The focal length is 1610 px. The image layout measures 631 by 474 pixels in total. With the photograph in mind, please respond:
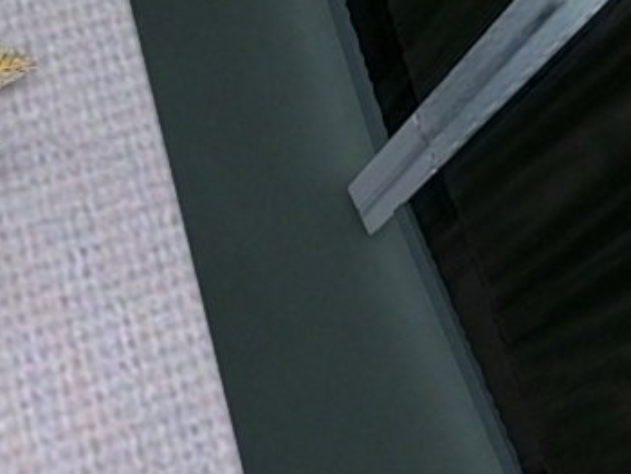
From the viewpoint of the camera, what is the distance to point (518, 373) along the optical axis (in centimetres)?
155.9

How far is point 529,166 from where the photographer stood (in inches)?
56.20

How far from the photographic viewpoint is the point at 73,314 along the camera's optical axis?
2.871 ft

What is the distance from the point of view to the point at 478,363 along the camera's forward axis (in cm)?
163.1

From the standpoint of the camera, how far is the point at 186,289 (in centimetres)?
89.8

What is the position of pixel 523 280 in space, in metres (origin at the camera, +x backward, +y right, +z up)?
(-1.494, 0.192, -0.040)

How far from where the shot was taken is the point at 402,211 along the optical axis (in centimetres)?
166.5

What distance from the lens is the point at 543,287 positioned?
4.810ft

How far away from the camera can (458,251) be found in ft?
5.234

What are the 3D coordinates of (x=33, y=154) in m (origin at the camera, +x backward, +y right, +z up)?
(-0.898, -0.159, 0.047)

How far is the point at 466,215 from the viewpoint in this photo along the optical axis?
1.560 meters
